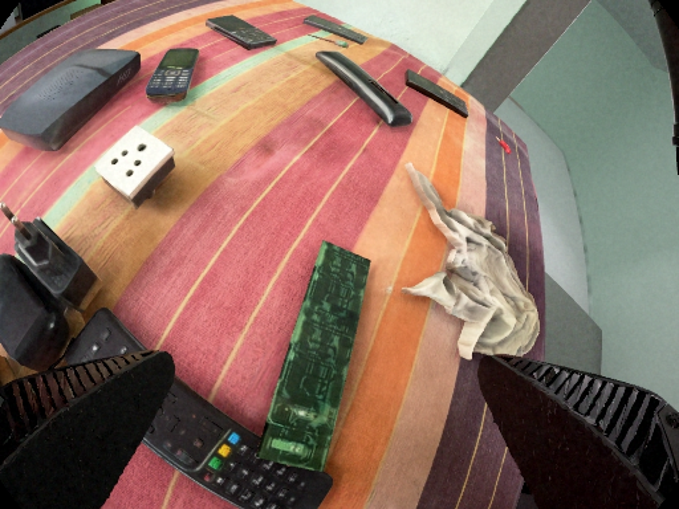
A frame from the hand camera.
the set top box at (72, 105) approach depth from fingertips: 3.5 inches
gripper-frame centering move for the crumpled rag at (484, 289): right by 5.3 inches, then down by 1.3 inches
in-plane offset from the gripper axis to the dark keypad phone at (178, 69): left by 6.7 inches, then up by 7.7 inches
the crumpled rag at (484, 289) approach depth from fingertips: 5.1 inches
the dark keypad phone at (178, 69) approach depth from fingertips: 7.2 inches
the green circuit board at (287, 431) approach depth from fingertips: 1.0 inches
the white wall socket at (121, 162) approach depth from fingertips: 2.9 inches
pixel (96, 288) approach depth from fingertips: 1.6 inches
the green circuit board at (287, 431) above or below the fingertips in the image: below
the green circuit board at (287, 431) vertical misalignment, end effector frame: down by 3.1 inches
